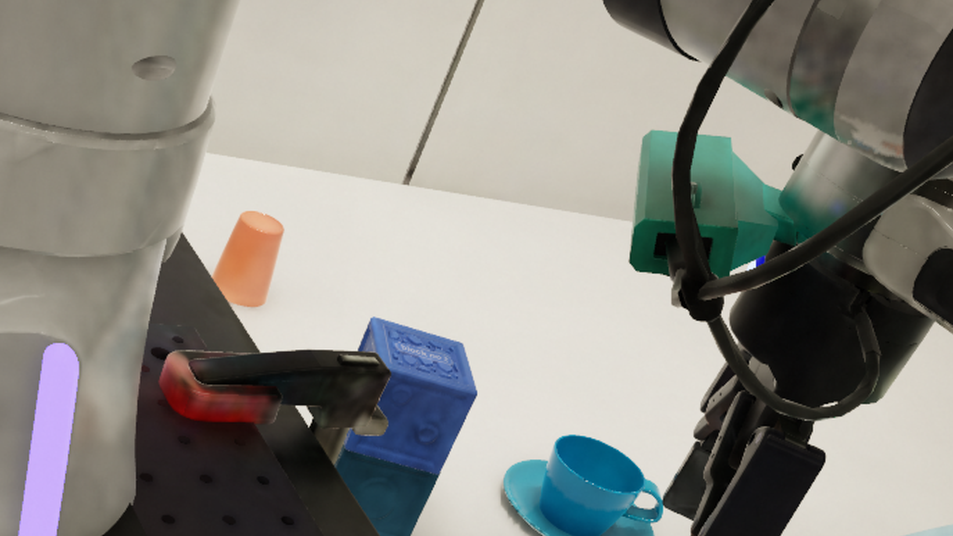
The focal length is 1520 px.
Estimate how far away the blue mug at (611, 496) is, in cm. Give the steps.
Actual size ≈ 7.5 cm
Edges: (544, 474), (662, 513)
Apparent size = sqrt((662 - 544)^2 + (513 - 474)^2) = 124 px
Distance = focal length * actual size / apparent size = 1520 * 7.5 / 124 = 91.9 cm
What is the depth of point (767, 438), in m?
0.61
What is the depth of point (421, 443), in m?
0.79
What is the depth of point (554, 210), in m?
1.37
